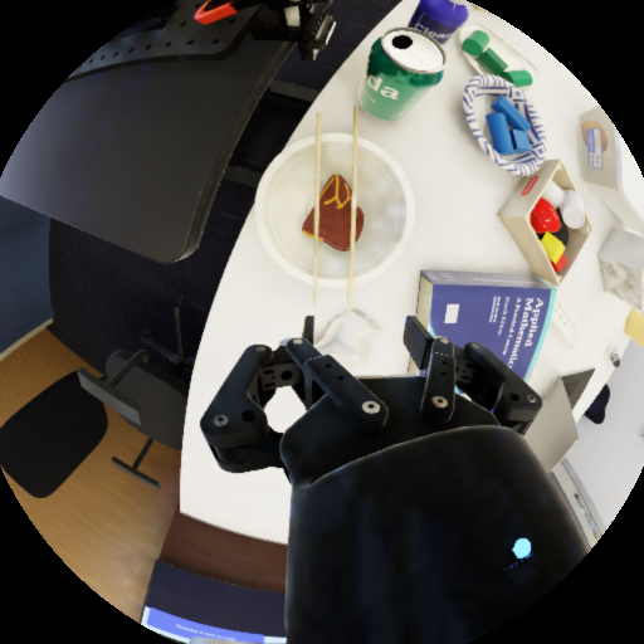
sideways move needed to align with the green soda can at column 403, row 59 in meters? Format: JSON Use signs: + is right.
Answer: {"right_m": 0.036}
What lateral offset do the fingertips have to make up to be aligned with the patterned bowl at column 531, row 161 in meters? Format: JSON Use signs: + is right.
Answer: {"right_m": 0.255}
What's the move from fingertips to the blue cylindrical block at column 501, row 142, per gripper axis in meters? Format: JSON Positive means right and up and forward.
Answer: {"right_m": 0.201, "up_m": 0.202, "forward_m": 0.105}
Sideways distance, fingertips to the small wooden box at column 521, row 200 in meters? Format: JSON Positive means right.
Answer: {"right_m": 0.233}
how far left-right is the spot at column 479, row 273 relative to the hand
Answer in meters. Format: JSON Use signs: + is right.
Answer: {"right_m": 0.194}
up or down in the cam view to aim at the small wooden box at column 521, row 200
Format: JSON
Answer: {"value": "up"}
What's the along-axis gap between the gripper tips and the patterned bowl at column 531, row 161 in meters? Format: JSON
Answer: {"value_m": 0.100}
